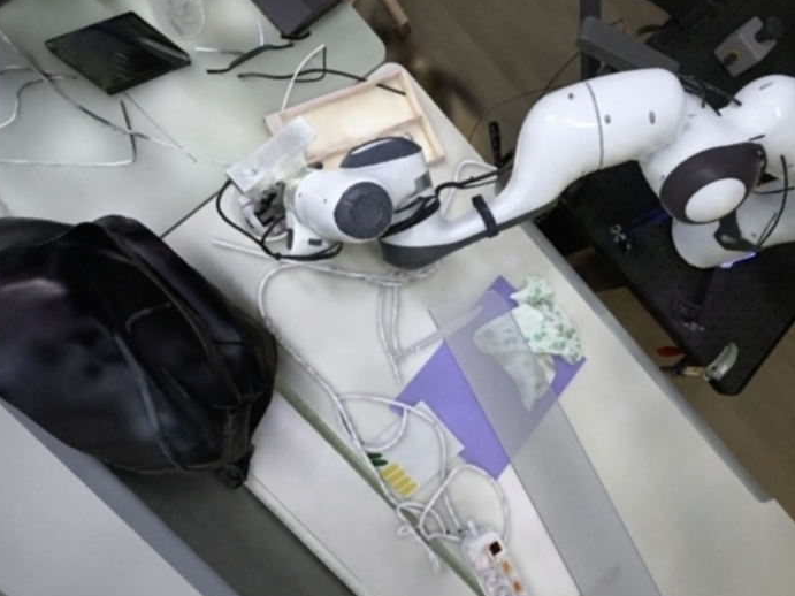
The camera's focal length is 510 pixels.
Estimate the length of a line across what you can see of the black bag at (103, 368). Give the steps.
Actual size ≈ 24.2 cm
Edge pixels: (78, 450), (147, 226)
Size in pixels = √((147 − 78)² + (450 − 226)²) = 234 px
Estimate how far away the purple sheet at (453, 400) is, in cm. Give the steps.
Actual size ≈ 21.6 cm
Edge pixels: (419, 370), (500, 441)
Size in pixels = √((500 − 419)² + (441 − 370)²) = 108 px
Distance = focal length × actual size / size in pixels = 510 × 21.6 / 108 = 102.0 cm
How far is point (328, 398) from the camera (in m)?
0.95
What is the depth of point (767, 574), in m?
1.15
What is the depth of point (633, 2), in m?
2.06
